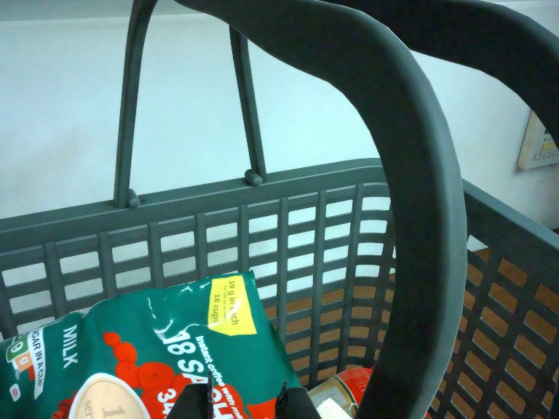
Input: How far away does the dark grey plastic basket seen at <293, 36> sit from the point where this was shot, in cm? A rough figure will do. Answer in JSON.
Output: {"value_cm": 17}
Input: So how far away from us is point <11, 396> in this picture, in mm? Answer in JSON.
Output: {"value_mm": 333}
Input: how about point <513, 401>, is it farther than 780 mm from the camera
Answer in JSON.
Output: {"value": false}
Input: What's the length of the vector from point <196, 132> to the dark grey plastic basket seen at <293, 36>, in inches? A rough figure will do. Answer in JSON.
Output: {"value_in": 16}
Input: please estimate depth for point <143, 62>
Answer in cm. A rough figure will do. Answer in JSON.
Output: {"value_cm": 51}
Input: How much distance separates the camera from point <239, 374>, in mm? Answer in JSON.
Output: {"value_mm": 366}
